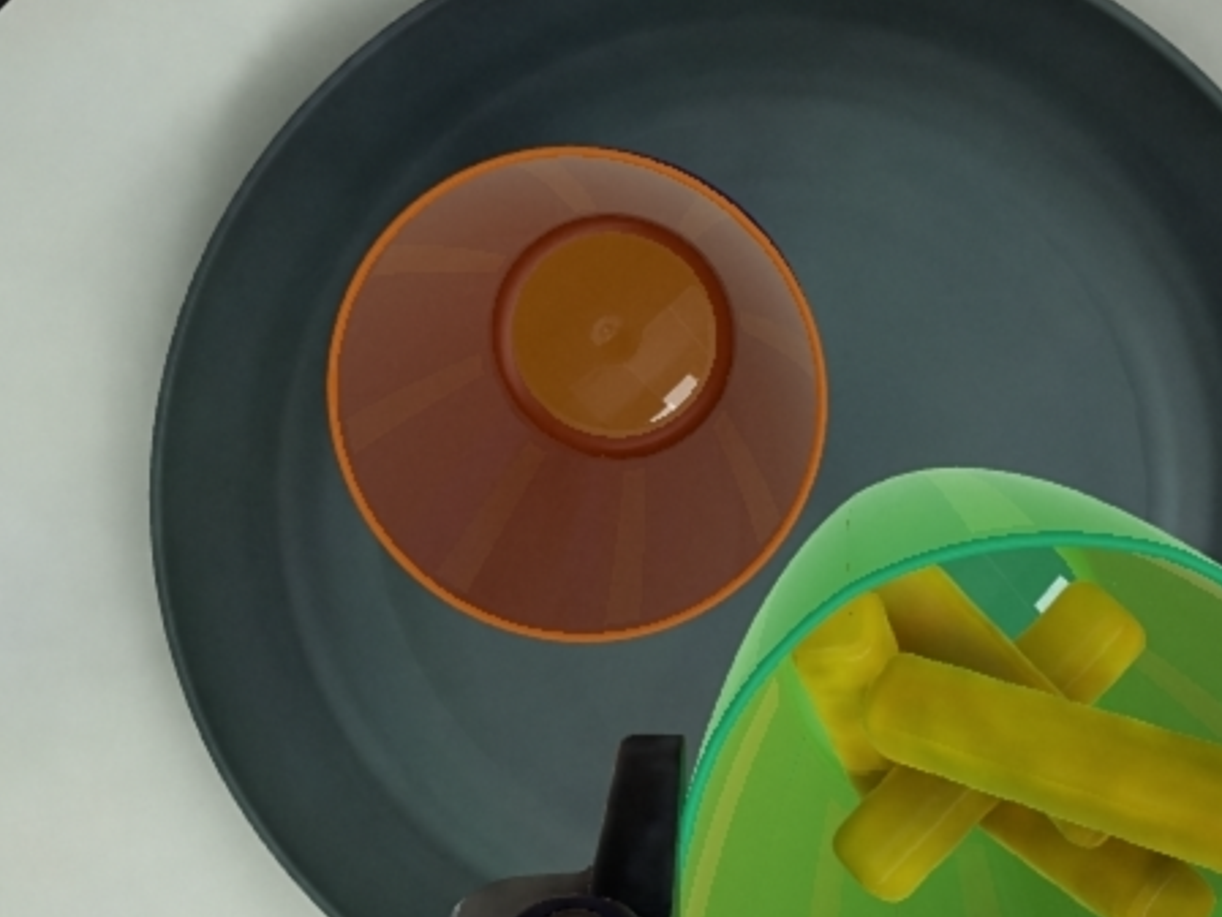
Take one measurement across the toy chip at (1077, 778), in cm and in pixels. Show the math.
Physical span ≈ 1.3 cm
Opposite edges: (1064, 818), (1100, 710)
Span in pixels = sqrt((1100 - 1064)^2 + (818 - 710)^2) = 114 px
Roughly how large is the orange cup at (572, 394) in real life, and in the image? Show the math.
Physical span ≈ 7.9 cm
Opposite edges: (326, 394), (826, 394)
Span in pixels = 826 - 326 = 500 px
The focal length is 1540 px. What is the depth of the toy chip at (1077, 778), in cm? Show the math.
Depth = focal length * physical span / span in pixels = 1540 * 1.3 / 114 = 17.6 cm
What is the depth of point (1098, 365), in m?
0.33
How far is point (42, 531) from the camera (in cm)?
35.5
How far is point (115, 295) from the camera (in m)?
0.34
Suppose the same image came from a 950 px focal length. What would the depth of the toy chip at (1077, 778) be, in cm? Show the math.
Depth = focal length * physical span / span in pixels = 950 * 1.3 / 114 = 10.8 cm
